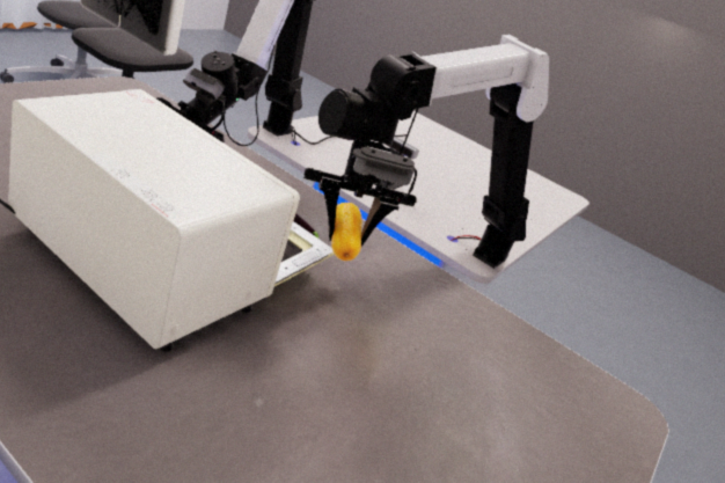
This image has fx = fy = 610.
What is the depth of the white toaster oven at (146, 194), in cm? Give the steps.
True span: about 40.9 cm
Edge pixels: (45, 97), (258, 301)
Span in pixels = sqrt((258 - 45)^2 + (301 - 97)^2) = 295 px
Depth = focal length * true span / span in pixels = 610 * 40.9 / 295 = 84.6 cm
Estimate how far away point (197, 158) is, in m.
0.83
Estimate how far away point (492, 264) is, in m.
1.22
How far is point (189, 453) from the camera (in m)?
0.67
